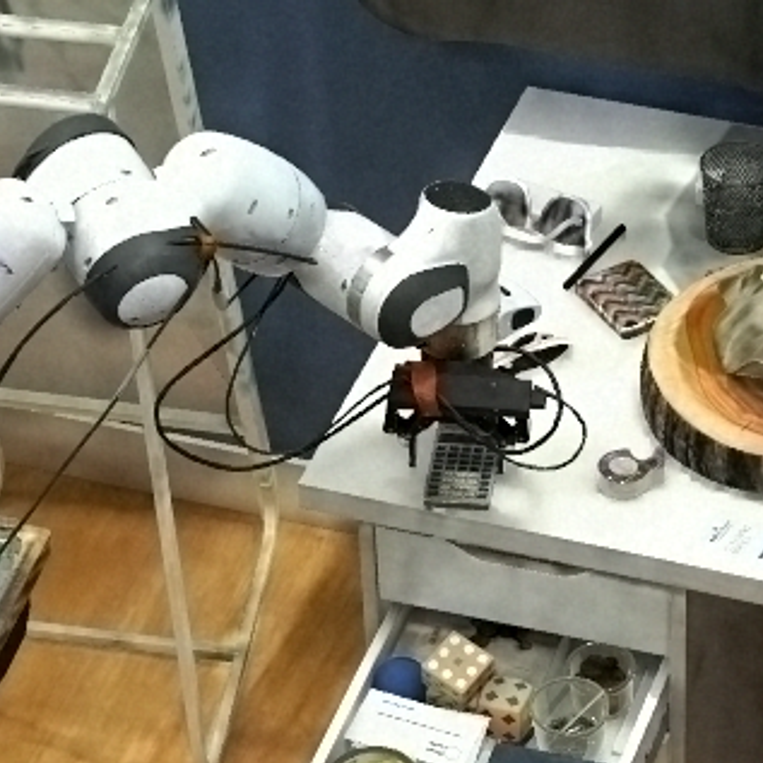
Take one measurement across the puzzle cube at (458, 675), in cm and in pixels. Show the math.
Physical size: about 6.9 cm
Opposite edges: (426, 659), (483, 688)
Apparent size = sqrt((483 - 426)^2 + (688 - 659)^2) = 64 px
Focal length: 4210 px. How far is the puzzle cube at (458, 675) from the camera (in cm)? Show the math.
Distance from the camera = focal length * physical size / apparent size = 4210 * 6.9 / 64 = 453.9 cm
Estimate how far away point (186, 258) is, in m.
3.82
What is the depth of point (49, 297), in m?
5.21
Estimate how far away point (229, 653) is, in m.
5.31
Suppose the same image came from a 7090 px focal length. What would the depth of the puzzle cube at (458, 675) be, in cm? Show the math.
Distance from the camera = focal length * physical size / apparent size = 7090 * 6.9 / 64 = 764.4 cm
